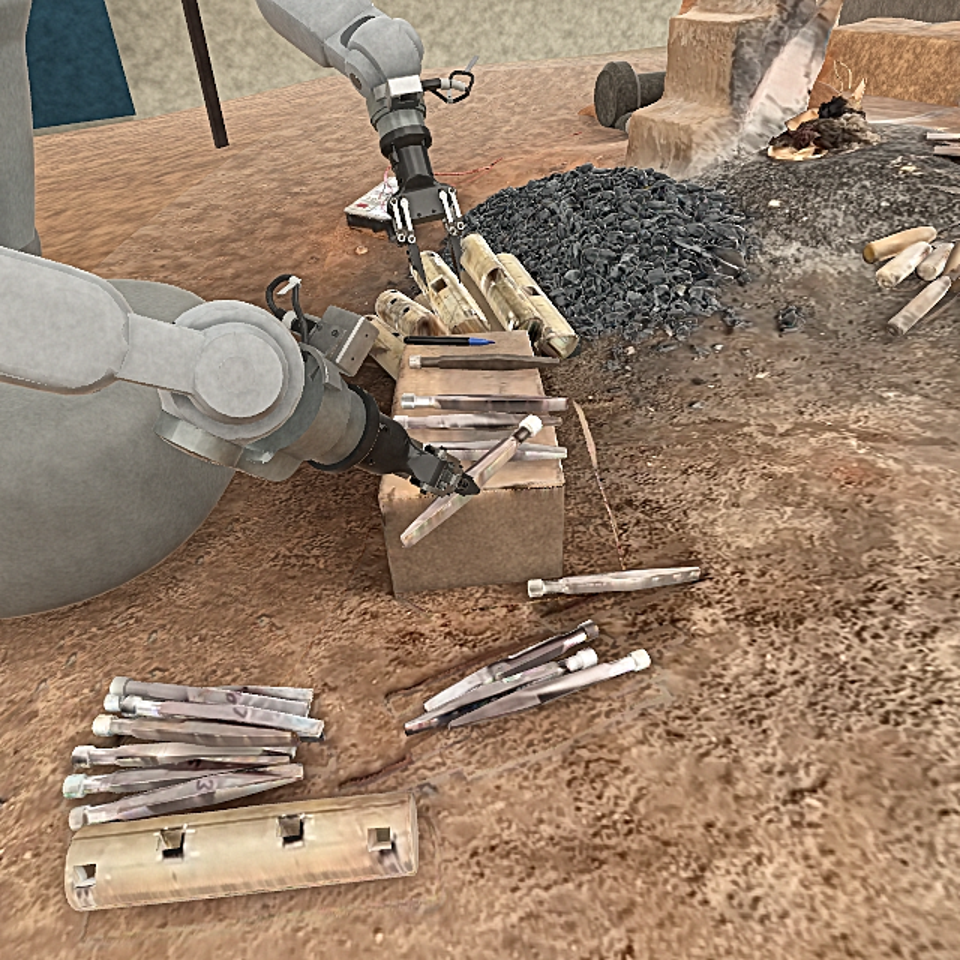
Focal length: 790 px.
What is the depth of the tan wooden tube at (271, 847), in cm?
61.9
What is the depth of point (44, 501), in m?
0.792
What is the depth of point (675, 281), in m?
1.430
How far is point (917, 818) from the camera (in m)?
0.652
